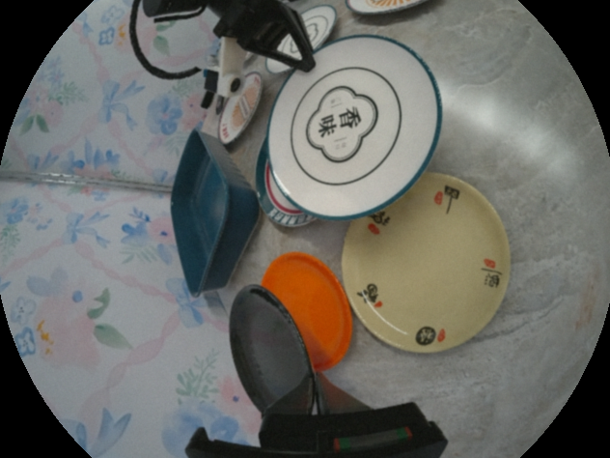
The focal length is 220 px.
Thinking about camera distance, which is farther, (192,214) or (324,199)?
(192,214)

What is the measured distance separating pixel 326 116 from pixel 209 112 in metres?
0.586

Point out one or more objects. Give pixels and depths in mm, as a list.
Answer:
- white plate (368, 133): 159 mm
- dark teal bin (211, 184): 478 mm
- yellow plate (435, 230): 159 mm

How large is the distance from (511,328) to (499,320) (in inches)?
0.57

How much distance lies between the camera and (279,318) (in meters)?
0.183

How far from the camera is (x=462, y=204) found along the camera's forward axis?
13.9cm

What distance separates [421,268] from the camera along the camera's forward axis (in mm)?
165

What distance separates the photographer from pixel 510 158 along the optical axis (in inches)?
4.48

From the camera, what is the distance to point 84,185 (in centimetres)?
45.7

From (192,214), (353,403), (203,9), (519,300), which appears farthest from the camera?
(192,214)

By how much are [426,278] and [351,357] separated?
124 mm

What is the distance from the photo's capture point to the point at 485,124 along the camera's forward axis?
127 millimetres

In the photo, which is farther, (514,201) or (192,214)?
(192,214)

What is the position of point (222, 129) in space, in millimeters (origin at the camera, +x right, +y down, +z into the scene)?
(-197, -236, 451)

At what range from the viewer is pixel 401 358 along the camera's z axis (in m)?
0.171

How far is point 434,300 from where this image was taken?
15.4cm

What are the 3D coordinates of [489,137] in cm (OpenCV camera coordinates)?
(15.9, -7.9, 12.5)

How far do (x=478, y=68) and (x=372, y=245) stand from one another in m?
0.220
